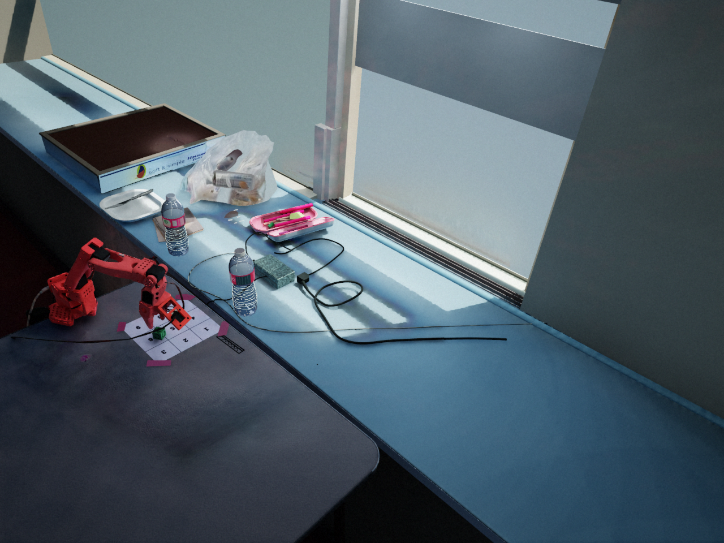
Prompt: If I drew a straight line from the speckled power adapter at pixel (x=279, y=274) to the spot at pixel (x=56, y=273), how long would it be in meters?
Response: About 1.63 m.

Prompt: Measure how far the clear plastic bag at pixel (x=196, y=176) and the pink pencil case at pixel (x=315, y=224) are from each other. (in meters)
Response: About 0.53 m.

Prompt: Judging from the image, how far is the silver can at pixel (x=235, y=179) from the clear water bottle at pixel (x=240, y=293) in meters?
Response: About 0.63 m.

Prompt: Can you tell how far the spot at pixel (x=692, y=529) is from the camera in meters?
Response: About 1.05 m.

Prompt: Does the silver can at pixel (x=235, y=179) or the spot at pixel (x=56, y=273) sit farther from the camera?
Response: The spot at pixel (x=56, y=273).

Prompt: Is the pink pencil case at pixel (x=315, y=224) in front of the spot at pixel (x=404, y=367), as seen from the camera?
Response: No.

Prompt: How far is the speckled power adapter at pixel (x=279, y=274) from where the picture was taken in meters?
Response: About 1.55 m.

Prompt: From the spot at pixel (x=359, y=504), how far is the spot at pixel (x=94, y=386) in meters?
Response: About 0.71 m.

